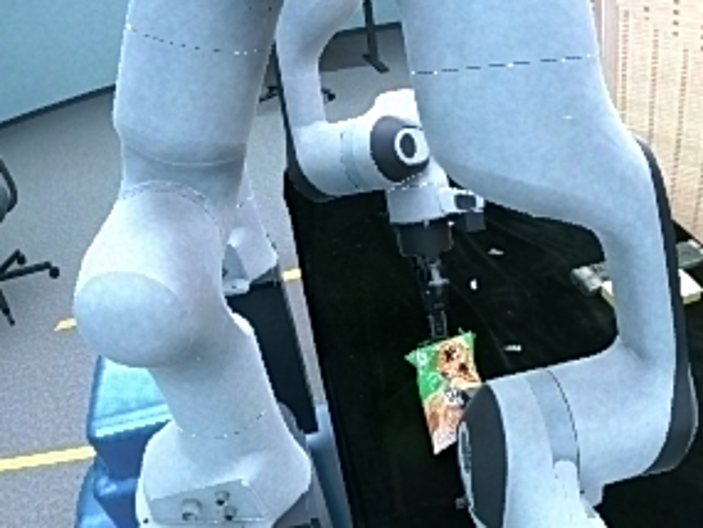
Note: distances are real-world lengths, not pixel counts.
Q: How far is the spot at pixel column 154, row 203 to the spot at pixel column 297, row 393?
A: Around 81.1 centimetres, point to point.
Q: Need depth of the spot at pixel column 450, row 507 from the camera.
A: Roughly 63.4 centimetres from the viewpoint.
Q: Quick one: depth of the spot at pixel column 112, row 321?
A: Somewhere near 40.3 centimetres.
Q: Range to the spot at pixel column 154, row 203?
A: That's 47.0 centimetres.
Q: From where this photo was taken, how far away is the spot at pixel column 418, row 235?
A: 81.7 centimetres from the camera.
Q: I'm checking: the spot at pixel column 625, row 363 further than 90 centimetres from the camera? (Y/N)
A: N
